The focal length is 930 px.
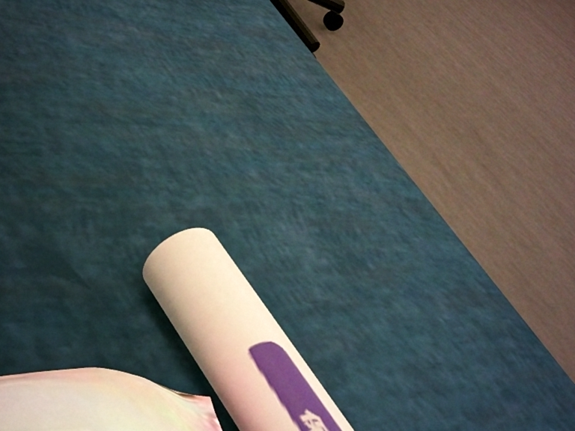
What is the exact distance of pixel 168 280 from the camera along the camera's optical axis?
39.3 cm

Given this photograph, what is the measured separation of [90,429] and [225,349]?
77 mm

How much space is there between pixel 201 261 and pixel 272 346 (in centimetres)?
5.0

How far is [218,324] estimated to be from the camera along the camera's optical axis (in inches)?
14.77

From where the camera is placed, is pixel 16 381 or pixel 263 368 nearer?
pixel 16 381

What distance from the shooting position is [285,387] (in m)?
0.357

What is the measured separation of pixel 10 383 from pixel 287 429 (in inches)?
4.06

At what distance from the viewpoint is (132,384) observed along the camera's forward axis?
13.25 inches

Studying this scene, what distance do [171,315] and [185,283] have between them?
0.051ft

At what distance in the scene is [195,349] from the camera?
1.249ft

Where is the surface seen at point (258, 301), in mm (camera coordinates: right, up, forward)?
(-12, -36, 389)

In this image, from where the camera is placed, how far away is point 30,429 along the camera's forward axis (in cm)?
29.5

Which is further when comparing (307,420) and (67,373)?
(307,420)

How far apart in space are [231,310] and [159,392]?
5.0 centimetres

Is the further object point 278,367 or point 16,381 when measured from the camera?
point 278,367

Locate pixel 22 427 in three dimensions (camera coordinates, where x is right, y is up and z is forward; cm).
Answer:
(-8.4, -6.7, 29.4)

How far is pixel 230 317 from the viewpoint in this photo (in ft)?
1.233

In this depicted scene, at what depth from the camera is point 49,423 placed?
301 mm

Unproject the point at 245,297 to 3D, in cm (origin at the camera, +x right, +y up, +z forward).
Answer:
(-1.7, -3.4, 38.5)

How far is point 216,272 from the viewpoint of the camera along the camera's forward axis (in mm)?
390

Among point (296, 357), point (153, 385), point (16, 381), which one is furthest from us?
point (296, 357)

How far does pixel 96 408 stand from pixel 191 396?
0.058 metres

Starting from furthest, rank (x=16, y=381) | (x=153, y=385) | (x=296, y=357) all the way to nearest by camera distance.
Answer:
(x=296, y=357) > (x=153, y=385) > (x=16, y=381)
